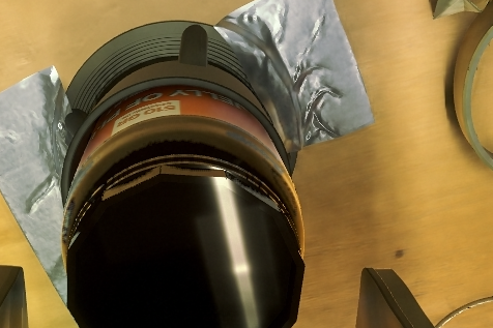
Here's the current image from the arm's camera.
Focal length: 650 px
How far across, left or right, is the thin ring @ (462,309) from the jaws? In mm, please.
Right by 135 mm

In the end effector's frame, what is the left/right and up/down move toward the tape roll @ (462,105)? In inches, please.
Right by 4.4 in / up by 1.1 in

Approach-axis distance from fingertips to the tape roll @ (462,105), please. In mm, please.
About 94 mm

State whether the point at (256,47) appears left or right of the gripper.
Right

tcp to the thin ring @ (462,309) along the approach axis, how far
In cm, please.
About 11.3 cm

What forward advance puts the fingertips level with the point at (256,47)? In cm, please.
About 11.1 cm

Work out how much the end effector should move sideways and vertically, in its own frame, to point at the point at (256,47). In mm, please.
Right by 31 mm / up by 49 mm

